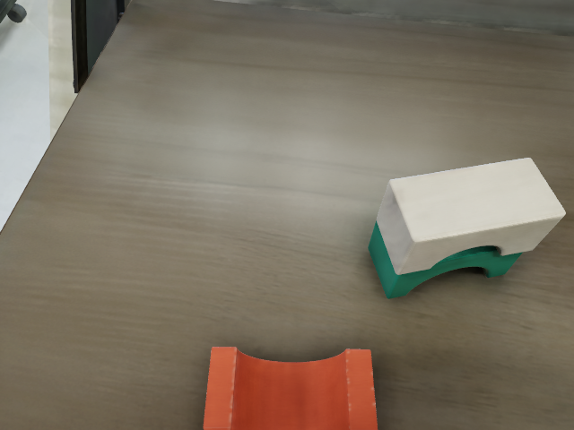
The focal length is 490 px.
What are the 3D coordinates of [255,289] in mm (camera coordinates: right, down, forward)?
(-15, 35, 228)

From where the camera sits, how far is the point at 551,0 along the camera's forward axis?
1.110 ft

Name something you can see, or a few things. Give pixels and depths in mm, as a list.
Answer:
- natural wood arch block (476,207): 183 mm

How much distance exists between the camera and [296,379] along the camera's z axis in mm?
194

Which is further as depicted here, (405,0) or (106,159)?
(405,0)

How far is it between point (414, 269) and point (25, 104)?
1353mm

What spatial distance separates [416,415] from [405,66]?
0.720ft

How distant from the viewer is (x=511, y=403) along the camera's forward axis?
0.200 meters

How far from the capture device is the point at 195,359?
20.8 centimetres

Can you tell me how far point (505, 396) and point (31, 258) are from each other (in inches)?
8.76

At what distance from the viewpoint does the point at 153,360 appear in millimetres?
208

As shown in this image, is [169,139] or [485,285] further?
[169,139]

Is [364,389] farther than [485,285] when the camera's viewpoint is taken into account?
No

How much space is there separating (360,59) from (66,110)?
9.51 inches

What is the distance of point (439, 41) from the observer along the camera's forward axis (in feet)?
1.108

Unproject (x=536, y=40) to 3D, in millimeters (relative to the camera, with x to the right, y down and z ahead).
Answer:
(174, -122, 340)

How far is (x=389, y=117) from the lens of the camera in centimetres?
29.4

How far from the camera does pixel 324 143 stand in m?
0.281
